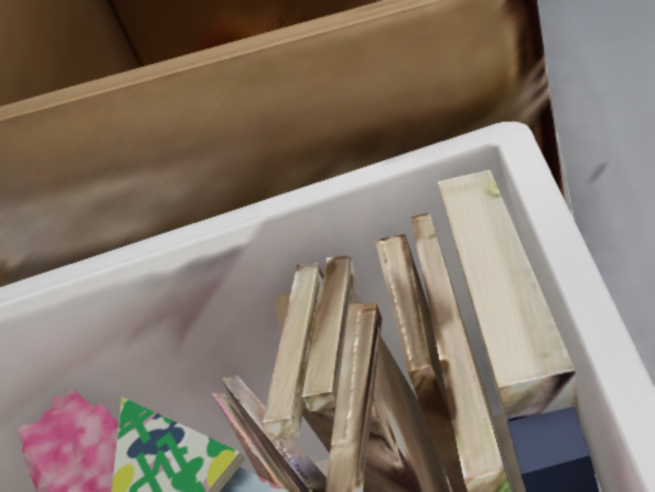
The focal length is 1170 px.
* **distance from the point at (56, 249) to the dark blue block at (567, 460):** 13.1 inches
* **range to the point at (621, 59):** 37.7 inches
* **measured distance the point at (150, 44) to the point at (276, 324):** 19.1 inches
* **nearer to lens (the point at (143, 247) / the dark blue block at (567, 460)):** The dark blue block at (567, 460)
* **the point at (325, 208) depth from viewpoint:** 22.6 inches
* **3D distance between the point at (525, 185) and the point at (325, 208):** 4.0 inches
* **dist the point at (143, 247) to the point at (621, 59):** 20.6 inches
* **the point at (150, 44) or the point at (525, 185) in front:** The point at (525, 185)
